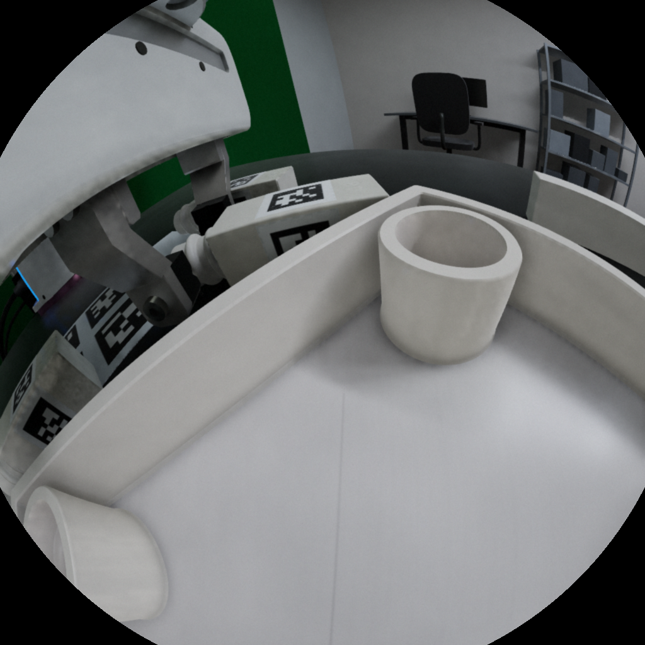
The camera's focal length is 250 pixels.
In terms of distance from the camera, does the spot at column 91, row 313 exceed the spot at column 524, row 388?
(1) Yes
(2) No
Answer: 1
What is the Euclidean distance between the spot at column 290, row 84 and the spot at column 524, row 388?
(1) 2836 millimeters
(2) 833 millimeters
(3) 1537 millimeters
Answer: 3
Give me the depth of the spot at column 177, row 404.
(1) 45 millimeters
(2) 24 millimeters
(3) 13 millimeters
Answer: 1
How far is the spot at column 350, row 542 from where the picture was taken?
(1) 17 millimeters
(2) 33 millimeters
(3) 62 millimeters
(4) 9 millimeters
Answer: 2
